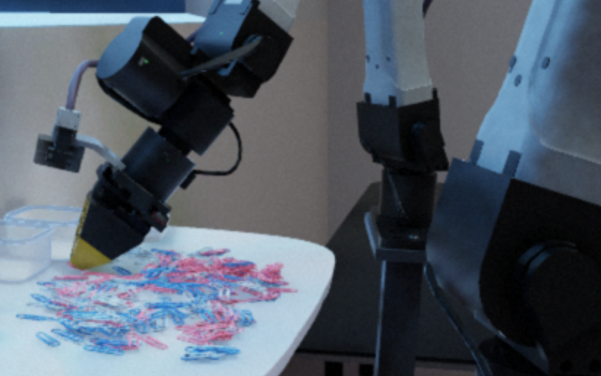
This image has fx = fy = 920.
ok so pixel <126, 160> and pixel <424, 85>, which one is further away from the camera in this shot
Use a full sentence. When pixel <126, 160> and pixel <424, 85> are compared by camera distance, the farther is pixel <424, 85>.
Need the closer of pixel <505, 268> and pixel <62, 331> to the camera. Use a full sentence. For pixel <505, 268> versus pixel <62, 331>, closer to the camera is pixel <505, 268>.
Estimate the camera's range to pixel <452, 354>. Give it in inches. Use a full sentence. The distance between the camera and pixel <452, 354> comes out to 48.2 in.
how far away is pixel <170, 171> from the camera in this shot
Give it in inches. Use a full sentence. The distance between the camera and pixel <170, 171> comes out to 32.7 in.
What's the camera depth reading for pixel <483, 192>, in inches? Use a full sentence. Relative to the camera, pixel <483, 192> sits at a depth of 15.7 in.
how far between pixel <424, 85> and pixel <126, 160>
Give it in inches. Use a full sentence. The Euclidean distance from pixel <424, 85> to pixel <126, 160> measures 13.4 in.
